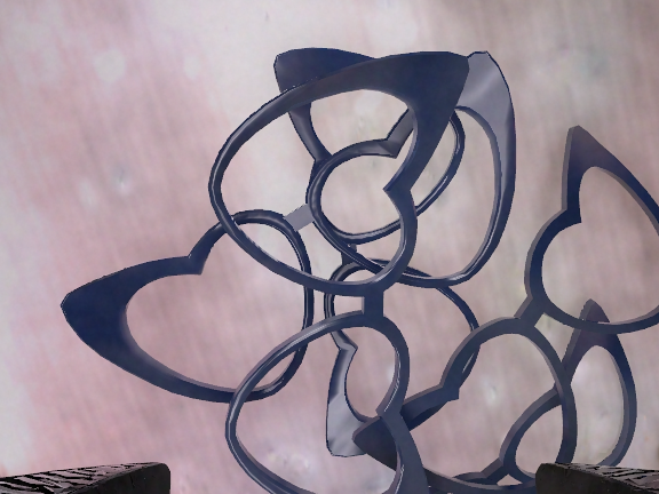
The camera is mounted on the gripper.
Measure how much further back the spot at pixel [344, 323] is relative to the spot at pixel [12, 489].
[1] 181 millimetres [2] 112 millimetres [3] 69 millimetres

3

How much distance lies between the spot at pixel [344, 323] and the spot at pixel [288, 97], point to point?
[1] 102 millimetres [2] 43 millimetres [3] 158 millimetres [4] 66 millimetres

4

Estimate how far the spot at pixel [447, 285] lies from the spot at pixel [652, 313] in the physical scene.
[1] 71 millimetres [2] 27 millimetres [3] 44 millimetres

1

